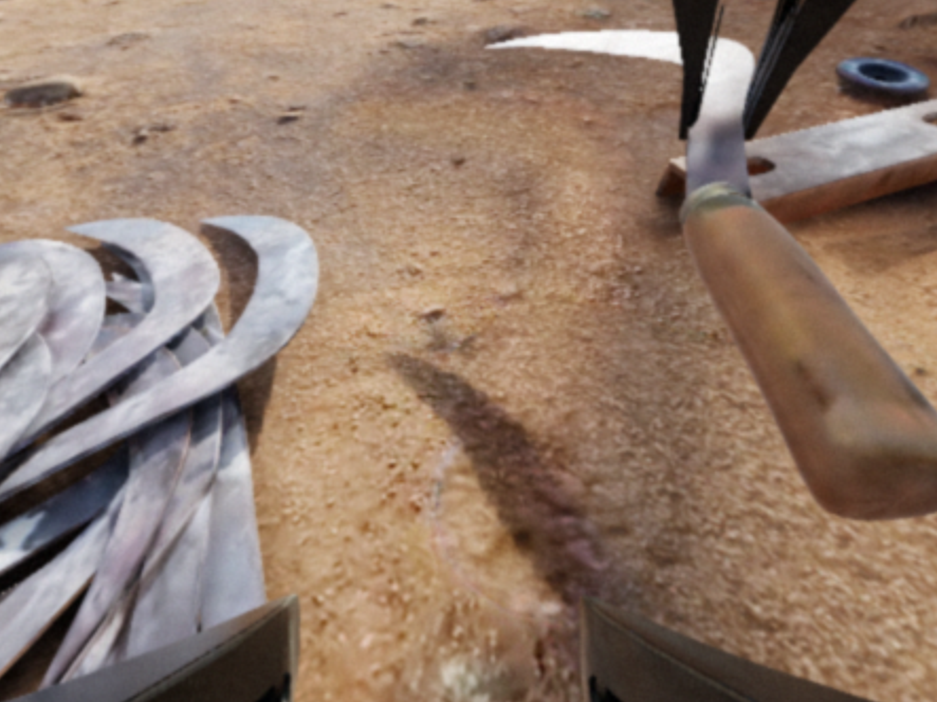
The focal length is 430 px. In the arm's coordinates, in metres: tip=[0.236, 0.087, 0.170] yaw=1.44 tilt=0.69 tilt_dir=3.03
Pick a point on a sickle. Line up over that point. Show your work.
Sickle: at (138, 516)
Spot straight below the gripper: (435, 666)
Offset right in the picture ≈ -0.131 m
Offset up in the picture ≈ 0.052 m
Picture right, in the arm's axes = (cos(yaw), sin(yaw)) = (cos(1.44), sin(1.44)) = (0.130, 0.991)
Picture up, in the arm's axes = (-sin(yaw), cos(yaw)) = (-0.991, 0.130)
Move = offset right × picture right + offset up × picture up = -0.131 × (0.130, 0.991) + 0.052 × (-0.991, 0.130) = (-0.069, -0.123) m
New position = tip + move = (0.236, 0.087) + (-0.069, -0.123) = (0.167, -0.036) m
Distance to move = √((-0.069)² + (-0.123)²) = 0.141 m
Lined up before the move (within 0.02 m)? 0.141 ≥ 0.02, so no
